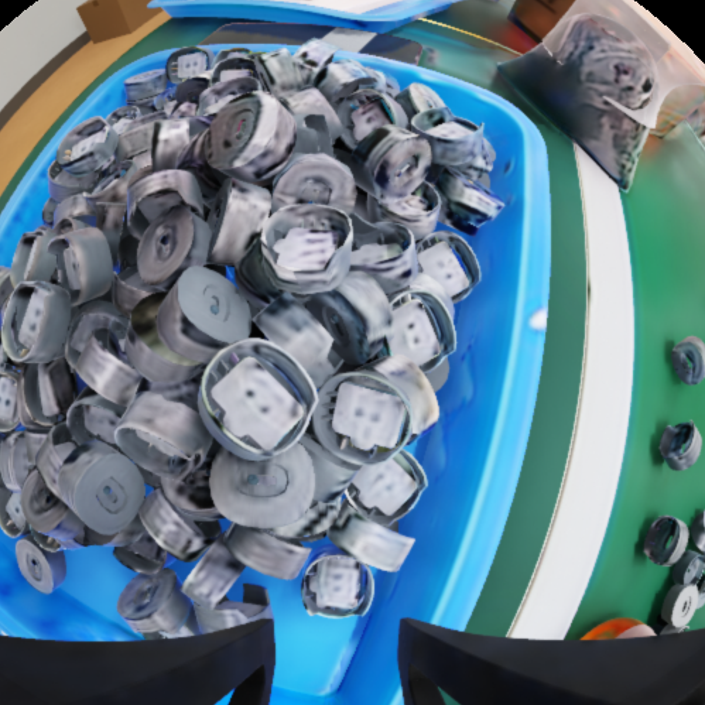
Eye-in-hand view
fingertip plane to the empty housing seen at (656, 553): 5 cm
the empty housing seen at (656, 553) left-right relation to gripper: right
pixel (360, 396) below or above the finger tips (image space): above
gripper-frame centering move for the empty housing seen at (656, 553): right: 18 cm, down: 2 cm
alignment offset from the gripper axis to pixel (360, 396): right: 1 cm, up: 7 cm
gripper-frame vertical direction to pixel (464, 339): up
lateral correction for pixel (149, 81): left
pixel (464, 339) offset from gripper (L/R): right: 5 cm
